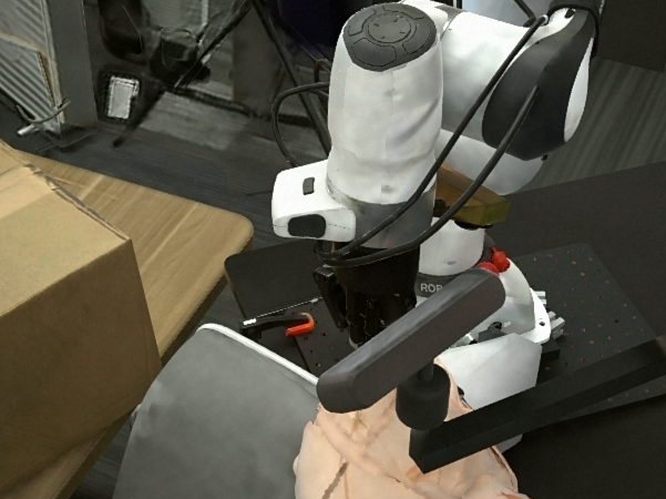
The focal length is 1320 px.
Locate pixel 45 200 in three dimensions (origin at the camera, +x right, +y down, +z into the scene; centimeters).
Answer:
(-35.5, -6.1, 164.1)

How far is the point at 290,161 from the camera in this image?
1.162 m

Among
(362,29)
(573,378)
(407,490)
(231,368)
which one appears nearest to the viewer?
(362,29)

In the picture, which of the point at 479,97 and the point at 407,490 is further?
the point at 407,490

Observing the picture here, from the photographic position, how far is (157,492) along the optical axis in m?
1.362

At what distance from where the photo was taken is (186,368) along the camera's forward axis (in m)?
1.342

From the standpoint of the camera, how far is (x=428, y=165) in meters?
1.026

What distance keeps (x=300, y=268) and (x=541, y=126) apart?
88.6 cm

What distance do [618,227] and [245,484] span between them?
0.862 m

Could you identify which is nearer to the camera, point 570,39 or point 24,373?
point 570,39

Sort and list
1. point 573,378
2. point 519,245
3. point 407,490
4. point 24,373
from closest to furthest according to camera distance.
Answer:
1. point 573,378
2. point 407,490
3. point 24,373
4. point 519,245

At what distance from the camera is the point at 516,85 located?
100.2 centimetres

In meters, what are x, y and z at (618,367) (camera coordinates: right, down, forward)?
(0.237, 0.098, 1.085)

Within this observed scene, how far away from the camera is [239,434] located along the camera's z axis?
130.5 centimetres

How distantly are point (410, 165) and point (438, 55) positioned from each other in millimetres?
88

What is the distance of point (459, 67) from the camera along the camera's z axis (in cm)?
102.2

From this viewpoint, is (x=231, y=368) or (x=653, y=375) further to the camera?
(x=231, y=368)

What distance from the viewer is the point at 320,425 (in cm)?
119.6

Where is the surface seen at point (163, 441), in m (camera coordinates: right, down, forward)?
(-0.172, 0.195, 1.340)

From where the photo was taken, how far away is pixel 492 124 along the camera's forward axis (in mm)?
1022

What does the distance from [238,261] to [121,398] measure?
28.5cm

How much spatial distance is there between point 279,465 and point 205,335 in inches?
6.41

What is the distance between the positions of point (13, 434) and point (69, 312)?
164 mm
